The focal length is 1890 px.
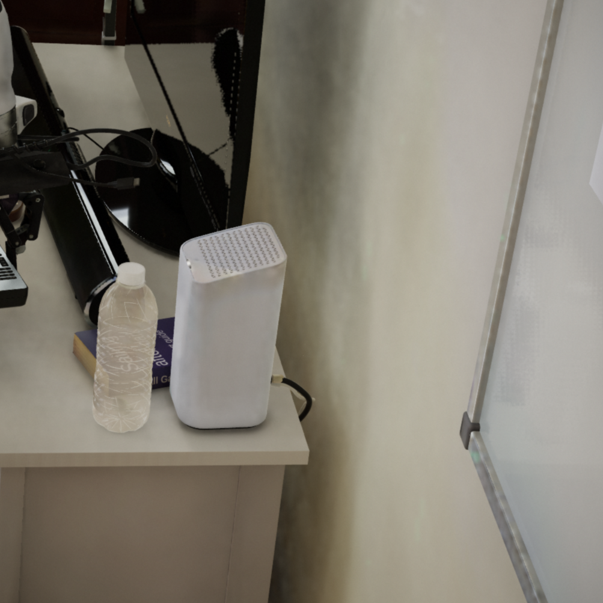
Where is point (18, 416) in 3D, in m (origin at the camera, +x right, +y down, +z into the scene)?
(-0.312, 0.127, 2.088)

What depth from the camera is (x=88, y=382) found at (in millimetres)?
2167

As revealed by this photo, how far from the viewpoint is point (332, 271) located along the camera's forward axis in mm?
2254

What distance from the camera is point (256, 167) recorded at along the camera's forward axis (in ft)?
9.430

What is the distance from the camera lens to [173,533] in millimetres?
2135

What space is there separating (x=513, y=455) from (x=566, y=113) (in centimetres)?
27.4

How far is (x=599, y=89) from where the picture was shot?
1.309m

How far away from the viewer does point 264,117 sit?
281.2 cm

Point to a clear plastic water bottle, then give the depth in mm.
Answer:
(116, 397), 2047 mm

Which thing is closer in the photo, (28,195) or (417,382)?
(417,382)

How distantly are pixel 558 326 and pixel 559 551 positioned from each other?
0.162 m

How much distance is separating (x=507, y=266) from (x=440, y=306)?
0.798 feet

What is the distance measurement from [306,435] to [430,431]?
629 millimetres

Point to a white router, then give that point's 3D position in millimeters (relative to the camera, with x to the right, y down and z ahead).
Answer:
(238, 265), at (-68, -39, 2032)

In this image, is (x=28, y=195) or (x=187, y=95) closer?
(x=28, y=195)

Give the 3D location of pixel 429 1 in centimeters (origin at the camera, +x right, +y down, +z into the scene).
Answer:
(12.4, -29.0, 182.8)

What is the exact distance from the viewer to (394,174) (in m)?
1.947

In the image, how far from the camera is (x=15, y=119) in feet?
6.969

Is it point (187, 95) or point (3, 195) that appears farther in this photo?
point (187, 95)
